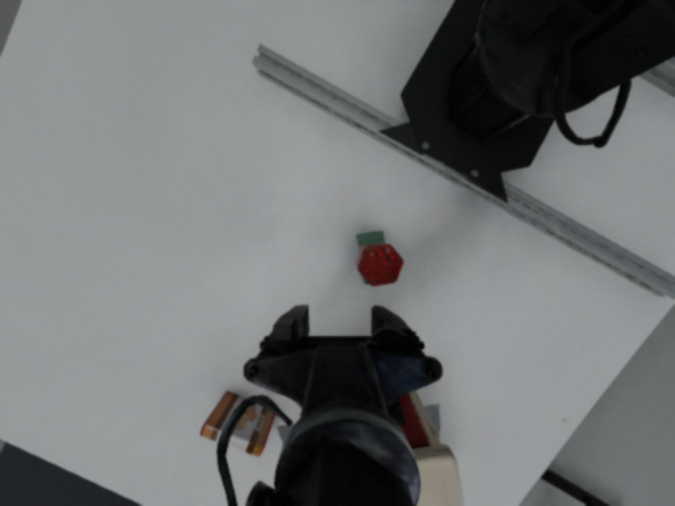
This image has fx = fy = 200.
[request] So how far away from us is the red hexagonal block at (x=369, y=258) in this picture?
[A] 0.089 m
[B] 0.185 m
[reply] [B]
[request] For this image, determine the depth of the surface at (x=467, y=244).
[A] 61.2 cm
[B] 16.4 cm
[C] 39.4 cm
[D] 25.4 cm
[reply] [D]
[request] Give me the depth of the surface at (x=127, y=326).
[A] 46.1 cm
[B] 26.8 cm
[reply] [B]
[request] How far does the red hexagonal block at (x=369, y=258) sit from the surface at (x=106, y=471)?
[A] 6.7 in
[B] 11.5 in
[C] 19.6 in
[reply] [C]
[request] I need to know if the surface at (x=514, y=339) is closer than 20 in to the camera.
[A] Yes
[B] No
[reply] [A]
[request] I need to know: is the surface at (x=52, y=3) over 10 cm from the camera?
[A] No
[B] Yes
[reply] [B]
